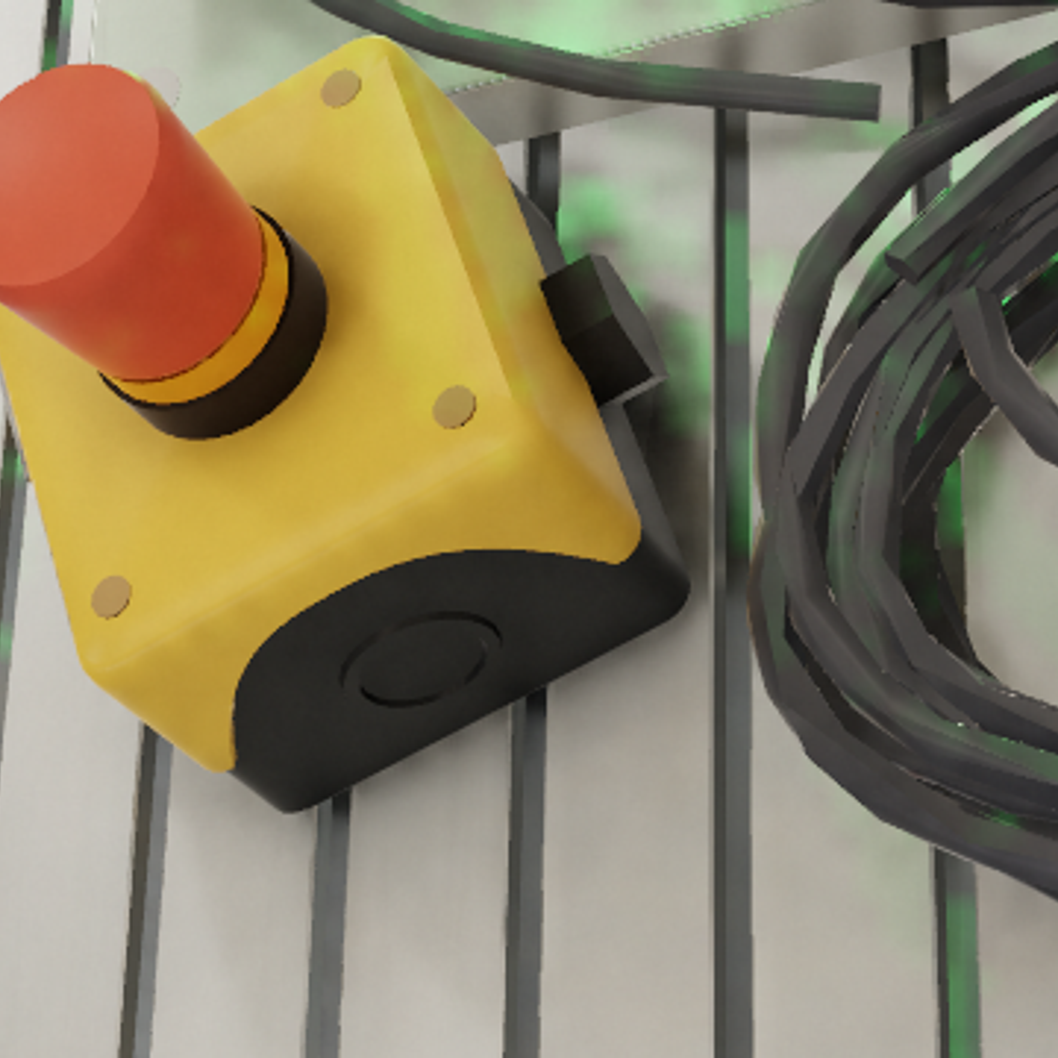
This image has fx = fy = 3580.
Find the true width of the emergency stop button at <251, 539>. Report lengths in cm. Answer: 8.5
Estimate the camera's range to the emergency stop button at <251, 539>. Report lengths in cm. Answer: 45.7
